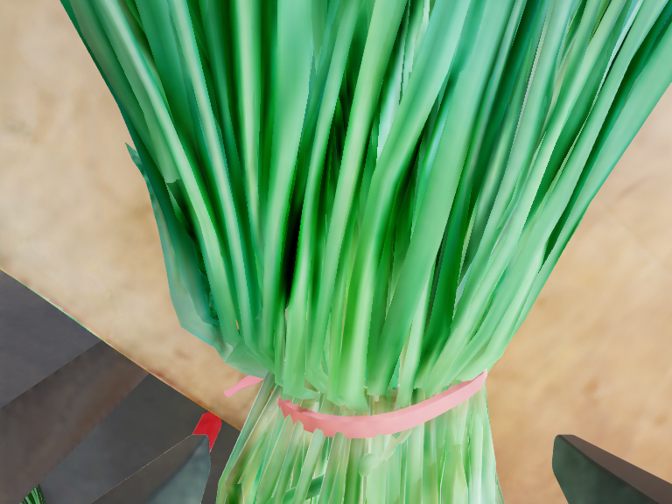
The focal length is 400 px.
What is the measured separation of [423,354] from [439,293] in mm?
17

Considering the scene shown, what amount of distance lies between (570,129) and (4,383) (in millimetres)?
309

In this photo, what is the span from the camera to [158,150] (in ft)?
0.33

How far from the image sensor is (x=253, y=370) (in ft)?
0.38

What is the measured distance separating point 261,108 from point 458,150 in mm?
41

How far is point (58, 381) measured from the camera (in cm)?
27.5

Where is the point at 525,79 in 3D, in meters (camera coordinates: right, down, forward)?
(0.042, -0.038, 0.087)

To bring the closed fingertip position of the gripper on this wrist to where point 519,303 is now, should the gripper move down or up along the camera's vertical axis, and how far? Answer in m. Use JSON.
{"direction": "up", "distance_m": 0.039}

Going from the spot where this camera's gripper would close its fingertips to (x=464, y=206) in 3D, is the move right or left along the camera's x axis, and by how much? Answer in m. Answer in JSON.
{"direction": "right", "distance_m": 0.017}

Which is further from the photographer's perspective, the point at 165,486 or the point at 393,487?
the point at 393,487

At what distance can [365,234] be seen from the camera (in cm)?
8.3

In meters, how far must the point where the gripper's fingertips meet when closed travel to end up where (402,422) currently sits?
0.01

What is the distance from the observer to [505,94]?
0.09 m

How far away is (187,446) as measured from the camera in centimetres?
9.2

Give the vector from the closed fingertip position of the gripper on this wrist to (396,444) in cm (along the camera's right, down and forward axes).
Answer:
(0.4, -0.2, 0.0)

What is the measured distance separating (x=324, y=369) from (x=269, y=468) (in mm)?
30

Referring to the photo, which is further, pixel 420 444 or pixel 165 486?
pixel 420 444

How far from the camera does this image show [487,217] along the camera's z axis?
94 millimetres

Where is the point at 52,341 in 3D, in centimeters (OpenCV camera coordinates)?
(-20.4, 6.5, 28.6)

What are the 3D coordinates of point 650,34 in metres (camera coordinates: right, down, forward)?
(0.072, -0.050, 0.091)

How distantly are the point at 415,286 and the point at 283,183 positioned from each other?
36mm

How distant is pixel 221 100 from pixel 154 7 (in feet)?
0.07

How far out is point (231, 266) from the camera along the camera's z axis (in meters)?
0.10

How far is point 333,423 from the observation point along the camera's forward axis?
101 millimetres
